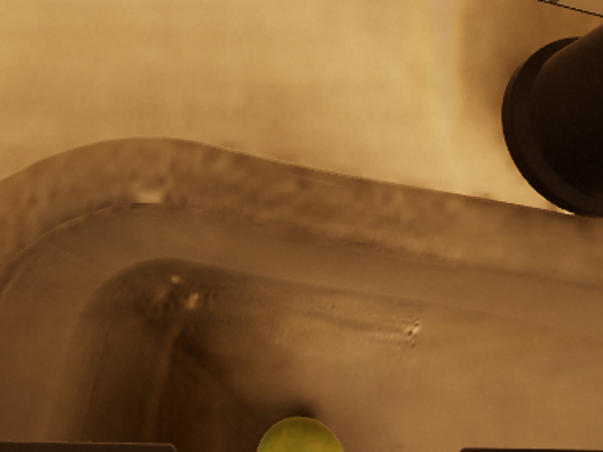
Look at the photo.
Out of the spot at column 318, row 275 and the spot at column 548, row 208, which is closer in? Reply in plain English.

The spot at column 318, row 275 and the spot at column 548, row 208 differ in depth, and the closer of them is the spot at column 548, row 208.

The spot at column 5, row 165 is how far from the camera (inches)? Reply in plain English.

In camera coordinates, the spot at column 5, row 165 has a depth of 3.3in.

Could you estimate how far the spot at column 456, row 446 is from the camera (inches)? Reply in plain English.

The distance between the lens and the spot at column 456, row 446 is 6.4in.

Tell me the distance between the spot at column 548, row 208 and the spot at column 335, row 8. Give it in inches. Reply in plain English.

The Euclidean distance from the spot at column 548, row 208 to the spot at column 335, row 8 measures 2.3in.

